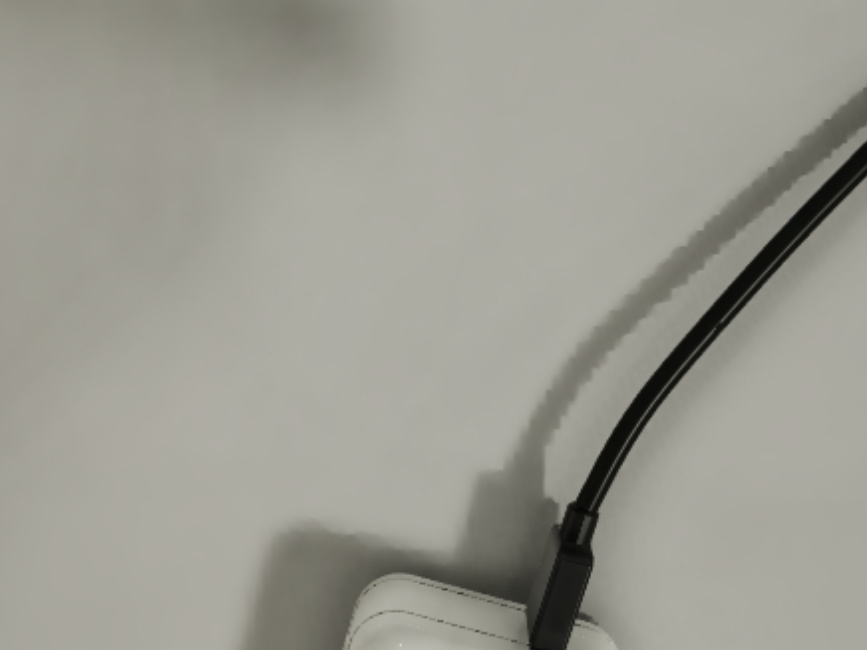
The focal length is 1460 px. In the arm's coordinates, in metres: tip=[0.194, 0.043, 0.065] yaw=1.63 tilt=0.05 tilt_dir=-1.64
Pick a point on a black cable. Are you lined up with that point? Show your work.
Black cable: at (639, 412)
Spot straight below the gripper: (468, 278)
Error right in the image ≈ 0.026 m
Error up in the image ≈ -0.018 m
Image right, in the arm's axes = (cos(yaw), sin(yaw)) = (cos(1.63), sin(1.63)) = (-0.059, 0.998)
Image up, in the arm's axes = (-sin(yaw), cos(yaw)) = (-0.998, -0.059)
Move = error right × image right + error up × image up = 0.026 × (-0.059, 0.998) + (-0.018) × (-0.998, -0.059) = (0.016, 0.027) m
Goal = tip + move = (0.194, 0.043) + (0.016, 0.027) = (0.210, 0.070) m
Length of the move = √(0.016² + 0.027²) = 0.031 m
Lined up (within 0.02 m)? 0.031 ≥ 0.02, so no
